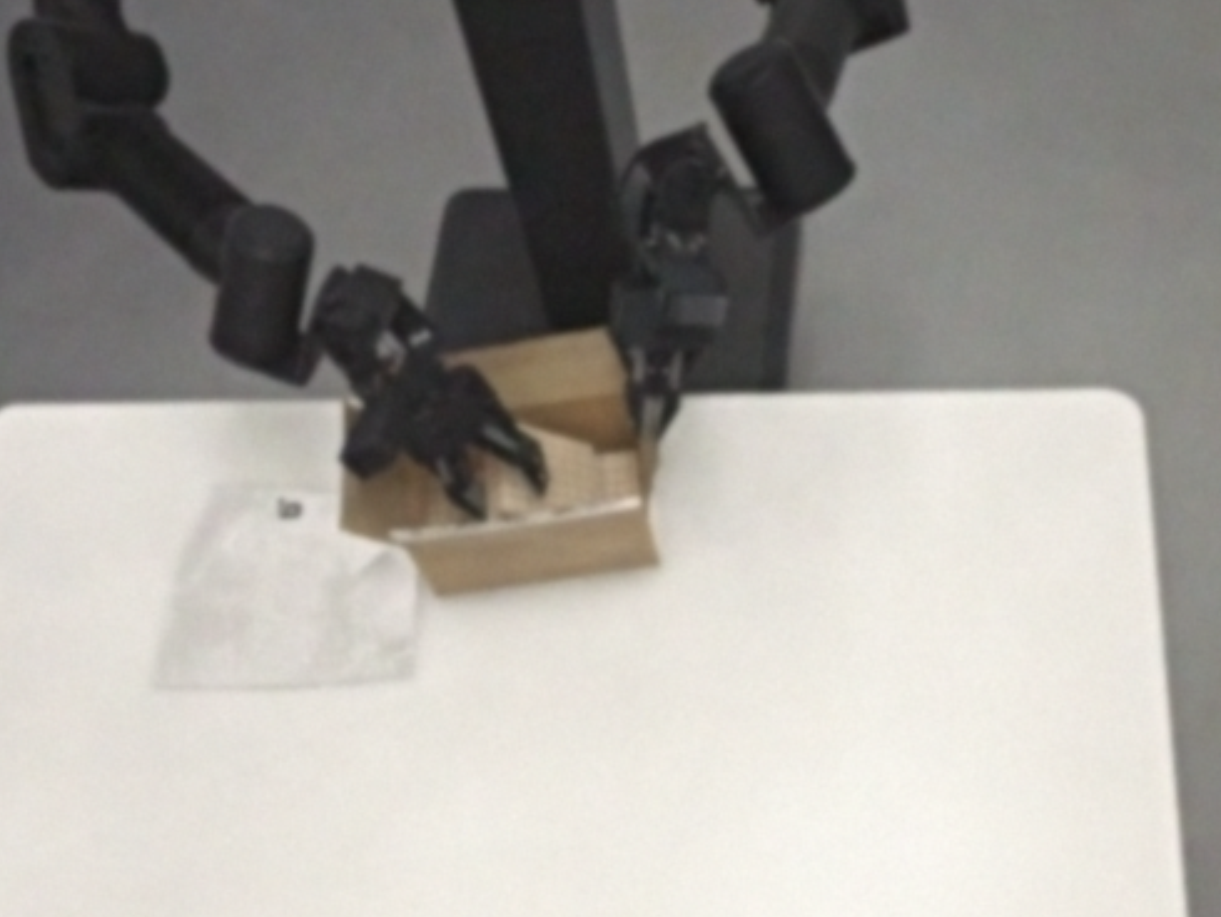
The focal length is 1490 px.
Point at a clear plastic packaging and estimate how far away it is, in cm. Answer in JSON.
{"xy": [245, 589], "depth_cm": 148.2}
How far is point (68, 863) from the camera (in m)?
1.395
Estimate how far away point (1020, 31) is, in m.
2.650
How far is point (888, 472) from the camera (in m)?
1.416
